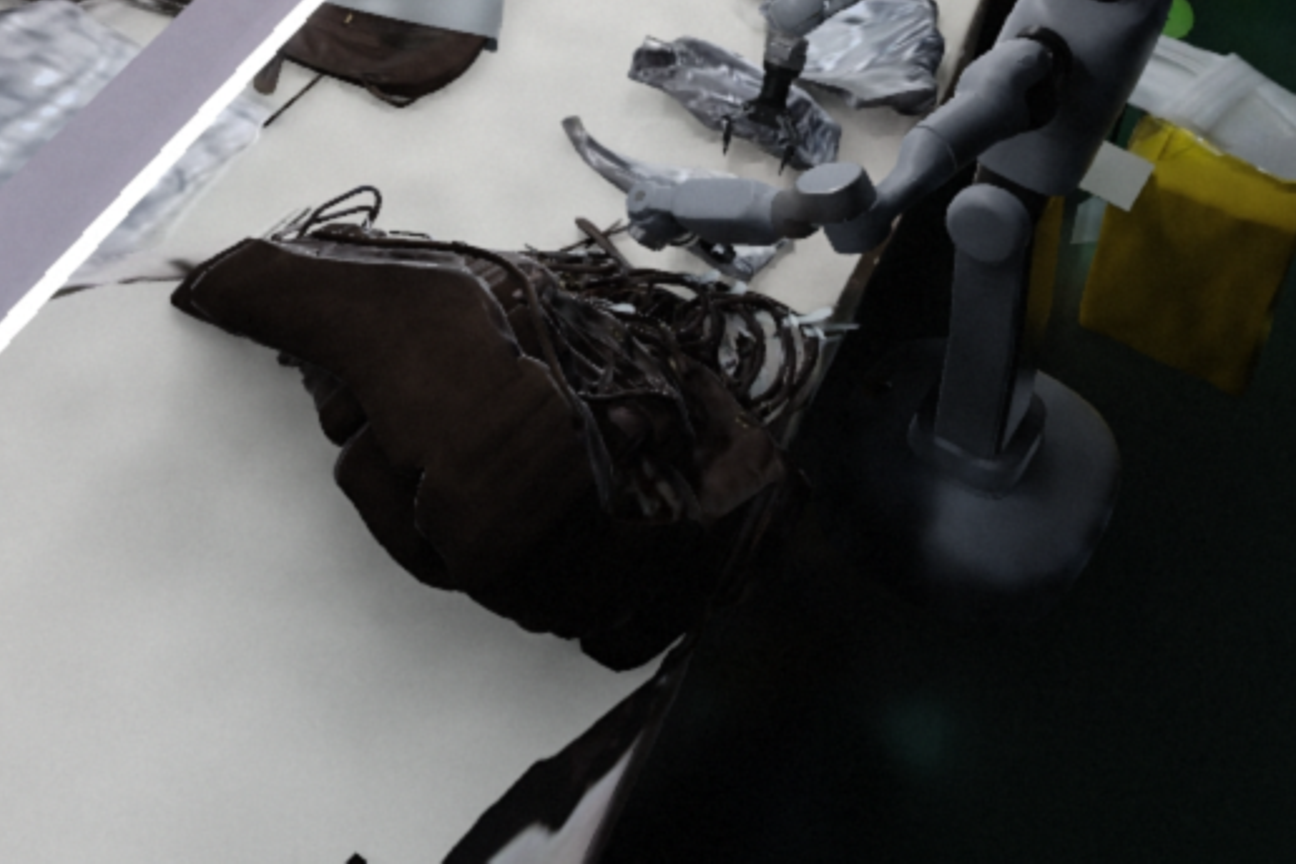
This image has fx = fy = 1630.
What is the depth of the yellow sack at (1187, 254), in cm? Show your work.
Actual span ≈ 41.9 cm
Edge pixels: (1103, 220), (1285, 294)
Apparent span = sqrt((1285 - 1103)^2 + (294 - 220)^2) = 196 px
Depth = focal length * actual span / apparent span = 1630 * 41.9 / 196 = 348.5 cm
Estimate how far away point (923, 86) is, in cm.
307.9
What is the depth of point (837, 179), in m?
2.18
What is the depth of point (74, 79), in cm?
282.6
